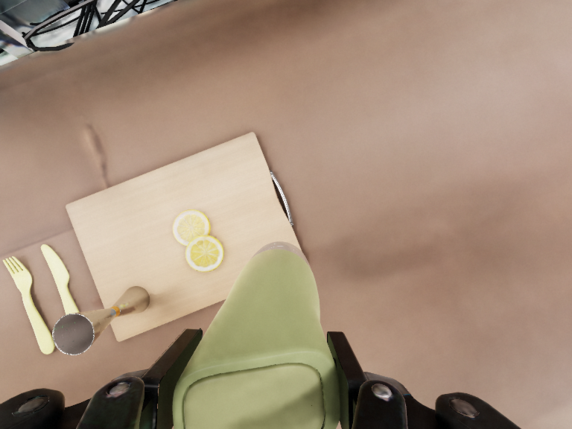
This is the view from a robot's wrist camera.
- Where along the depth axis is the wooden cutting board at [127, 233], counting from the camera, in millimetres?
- 388 mm
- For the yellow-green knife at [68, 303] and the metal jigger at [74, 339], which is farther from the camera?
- the yellow-green knife
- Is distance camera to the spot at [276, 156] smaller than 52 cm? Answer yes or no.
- yes
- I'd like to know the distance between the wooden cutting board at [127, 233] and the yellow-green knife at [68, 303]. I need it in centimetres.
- 15.2 cm
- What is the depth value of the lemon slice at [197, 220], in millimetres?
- 386 mm
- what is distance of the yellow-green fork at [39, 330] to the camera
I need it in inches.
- 15.3 in
